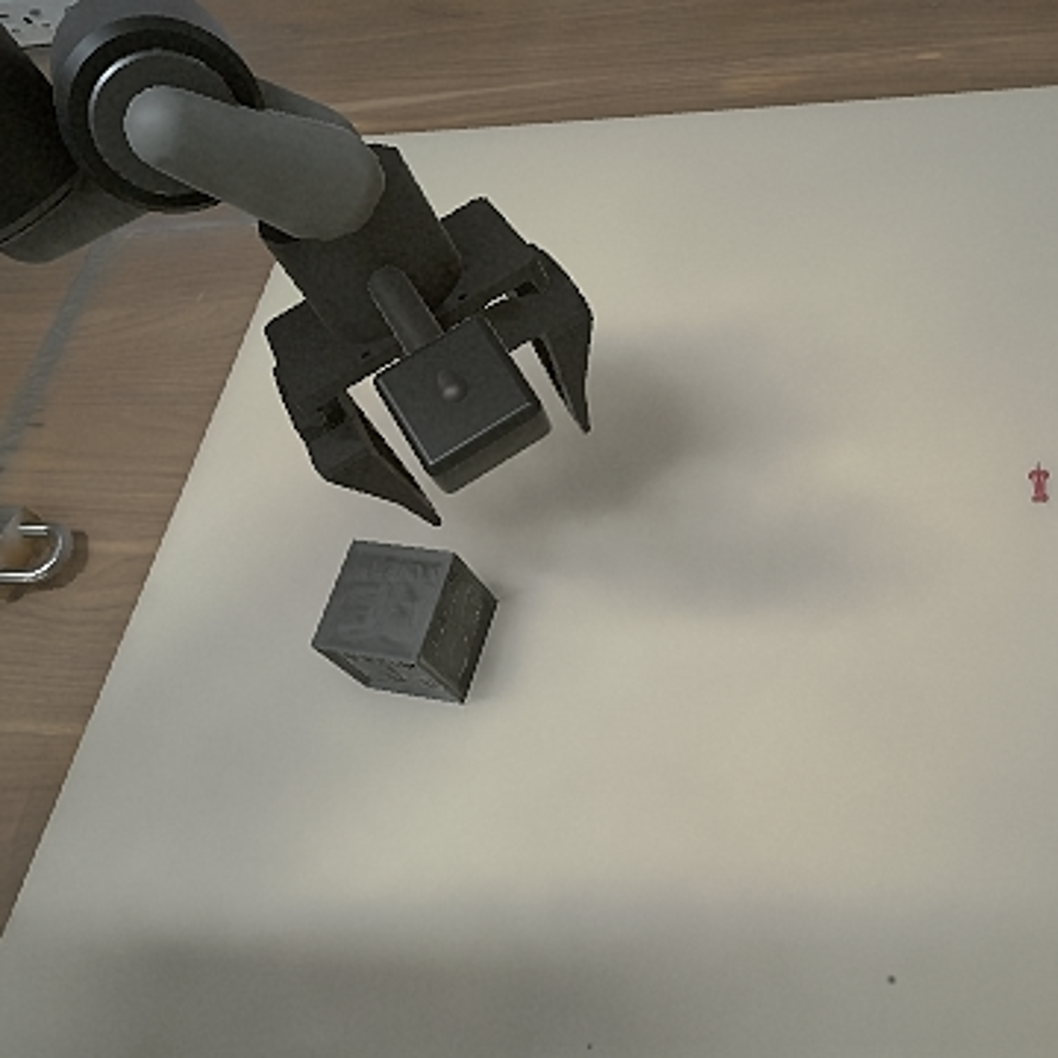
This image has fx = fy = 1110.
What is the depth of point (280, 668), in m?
0.55
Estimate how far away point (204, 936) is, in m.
0.49
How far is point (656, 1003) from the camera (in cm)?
43.4
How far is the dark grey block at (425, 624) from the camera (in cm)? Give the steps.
Real size ~ 7.4 cm
Opposite edges: (332, 593), (484, 644)
Apparent size = sqrt((484 - 332)**2 + (644 - 593)**2) = 160 px
Depth = focal length * real size / apparent size = 1110 * 7.4 / 160 = 51.3 cm
